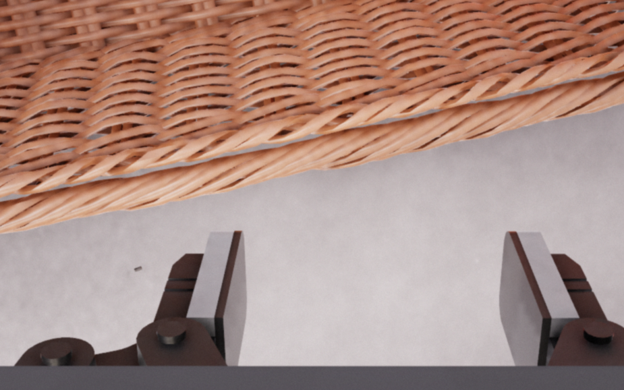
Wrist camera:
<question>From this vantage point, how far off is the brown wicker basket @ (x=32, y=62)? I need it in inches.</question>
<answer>11.5 inches.</answer>
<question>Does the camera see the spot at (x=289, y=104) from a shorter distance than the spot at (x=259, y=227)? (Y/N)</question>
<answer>Y.</answer>
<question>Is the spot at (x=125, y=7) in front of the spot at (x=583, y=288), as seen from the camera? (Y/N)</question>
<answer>N.</answer>
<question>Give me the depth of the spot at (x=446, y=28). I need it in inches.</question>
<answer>11.3 inches.</answer>
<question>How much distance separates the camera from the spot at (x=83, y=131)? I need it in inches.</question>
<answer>10.7 inches.</answer>
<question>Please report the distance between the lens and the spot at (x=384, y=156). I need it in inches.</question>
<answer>10.6 inches.</answer>
